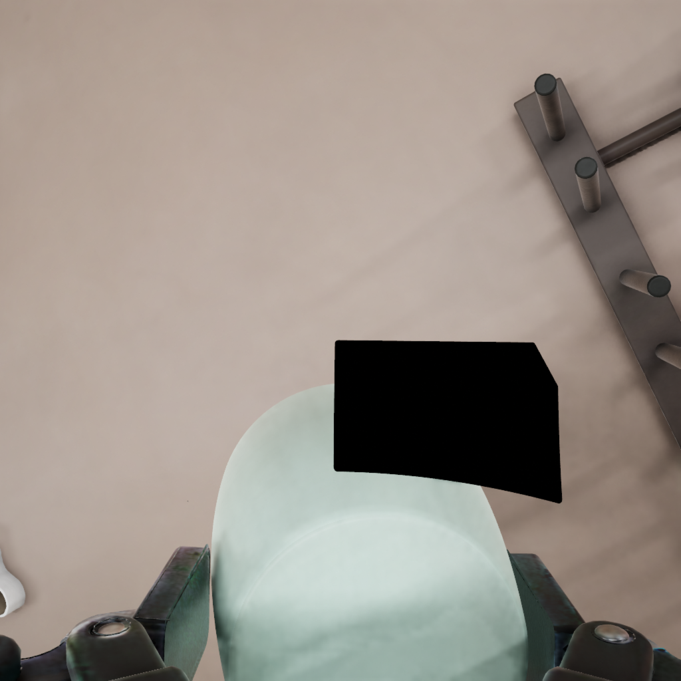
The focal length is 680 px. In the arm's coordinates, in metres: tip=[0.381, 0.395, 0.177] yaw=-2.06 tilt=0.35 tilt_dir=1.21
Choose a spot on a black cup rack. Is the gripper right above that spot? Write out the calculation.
Black cup rack: at (582, 193)
Spot straight below the gripper: (494, 409)
Offset right in the picture ≈ 0.043 m
Offset up in the picture ≈ 0.107 m
Picture right, in the arm's axes = (cos(yaw), sin(yaw)) = (cos(-2.06), sin(-2.06)) = (-0.470, -0.883)
Picture up, in the arm's axes = (-sin(yaw), cos(yaw)) = (0.883, -0.470)
Move = offset right · picture right + offset up · picture up = 0.043 · (-0.470, -0.883) + 0.107 · (0.883, -0.470) = (0.074, -0.088) m
Target = tip + move = (0.381, 0.395) + (0.074, -0.088) = (0.455, 0.307) m
Length of the move = √(0.074² + (-0.088)²) = 0.115 m
Lined up (within 0.02 m)? 0.115 ≥ 0.02, so no
